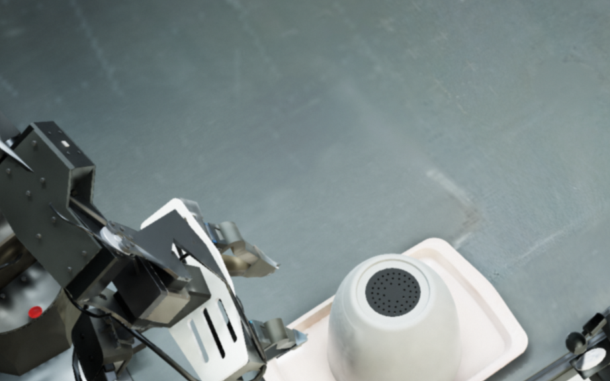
From the lens, the container at (x=388, y=350) is about one hundred thirty-five centimetres away.
From the lens, the surface at (x=171, y=290) is about one hundred twelve centimetres away.
From the lens, the surface at (x=533, y=331) is about one hundred forty-six centimetres away.
From the lens, the surface at (x=151, y=280) is about one hundred twelve centimetres away.
From the lens, the surface at (x=77, y=104) is about one hundred sixty-three centimetres away.
